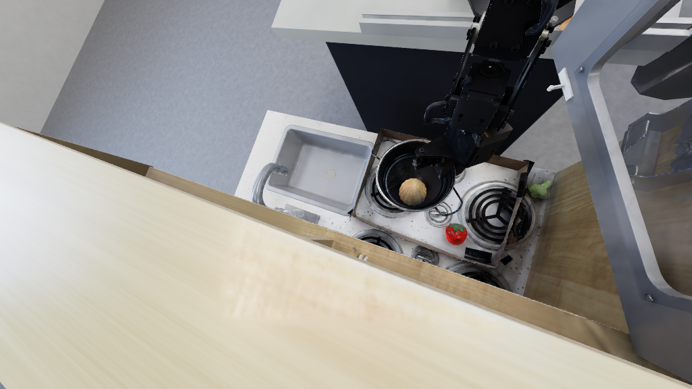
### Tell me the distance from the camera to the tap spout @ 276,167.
The tap spout @ 276,167 sits 0.452 metres from the camera.

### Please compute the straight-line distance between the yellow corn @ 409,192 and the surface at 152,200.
Going straight from the yellow corn @ 409,192 to the surface at 152,200 covers 0.245 metres.

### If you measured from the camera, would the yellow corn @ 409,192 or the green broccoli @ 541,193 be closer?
From the camera's viewpoint, the closer of the yellow corn @ 409,192 and the green broccoli @ 541,193 is the yellow corn.

